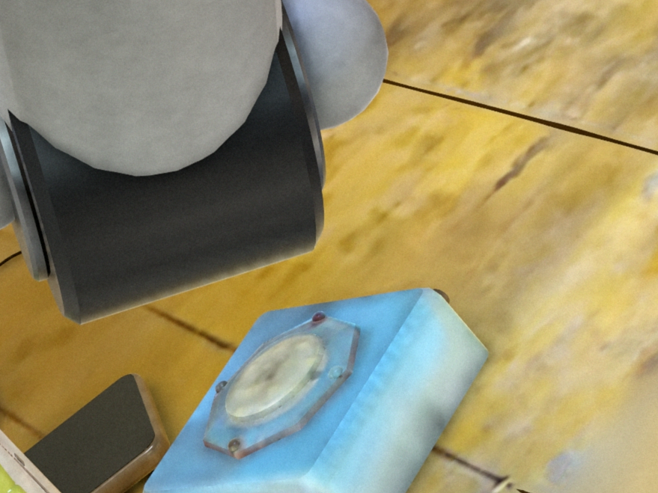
1. Please report the distance between the lens and the point at (19, 490).
101.4 cm
2. Where along the depth axis is the blue square box @ (367, 395), counting from the camera?
104.8 cm
3. For the point at (108, 416) and the point at (331, 395), how much farther from the camera is the first?
17.1 cm
4. Which is the closer of the two, the point at (226, 266) or the point at (85, 478)?
the point at (226, 266)
5. Distance between the blue square box @ (367, 395) and the point at (114, 284) please
40.8 cm
6. which is nearer, the point at (114, 284) or the point at (97, 435)
the point at (114, 284)
7. Checking: how far is the point at (85, 478) from the point at (19, 490)?
18.6 cm
